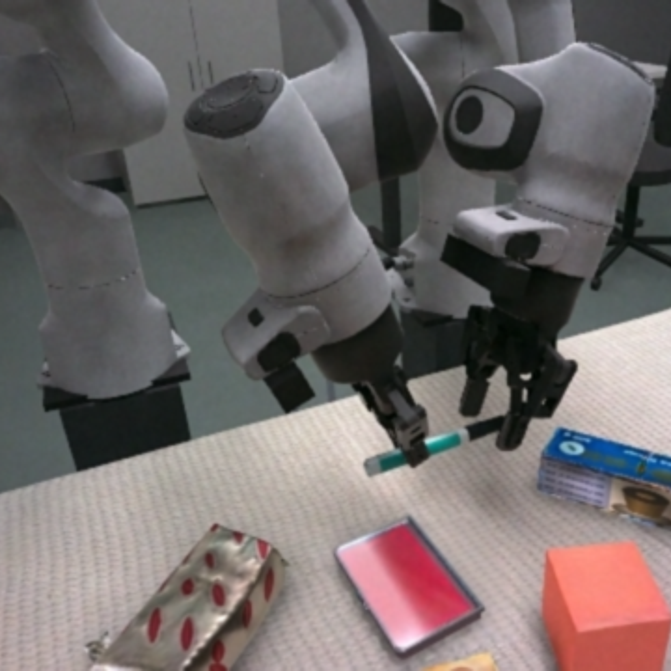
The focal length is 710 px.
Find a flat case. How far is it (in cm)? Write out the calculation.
Pixel: (390, 589)
Opposite edges: (366, 611), (445, 557)
Apparent size = sqrt((445 - 366)^2 + (611 - 557)^2) = 96 px
Actual size: about 8.3 cm
Distance = focal length * actual size / apparent size = 710 * 8.3 / 96 = 61.4 cm
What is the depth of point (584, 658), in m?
0.494
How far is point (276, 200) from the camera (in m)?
0.444
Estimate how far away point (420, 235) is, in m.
1.053
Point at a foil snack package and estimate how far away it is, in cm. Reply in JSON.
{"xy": [202, 595], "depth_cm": 54.4}
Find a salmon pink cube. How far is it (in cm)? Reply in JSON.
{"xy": [632, 617], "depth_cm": 48.9}
